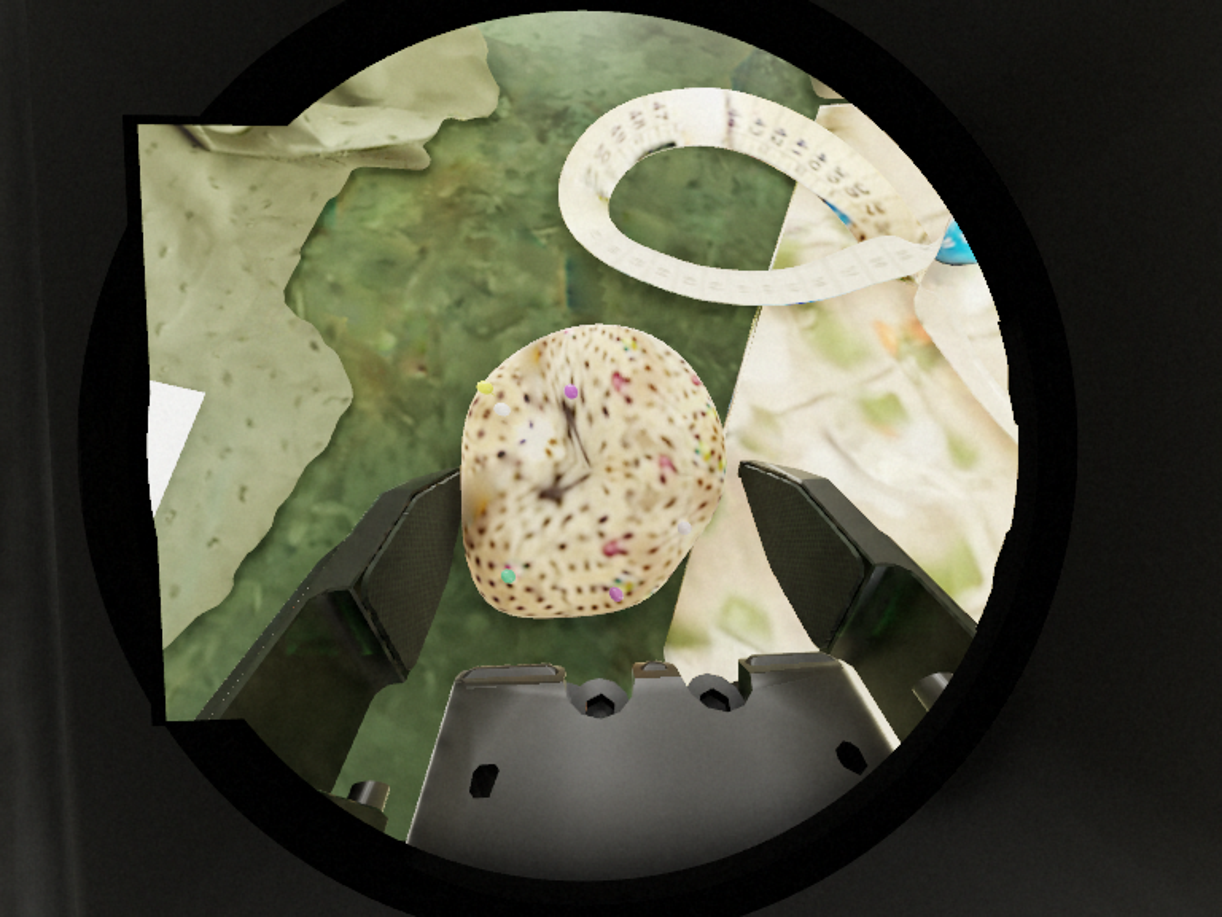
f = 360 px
Is the beige dotted pincushion small enough across to fit a 5.7 cm opening? Write 1 for yes and 0 for no. 0
How far is the beige dotted pincushion from me, looking through this camera? [cm] Leave out the unit. 9.6
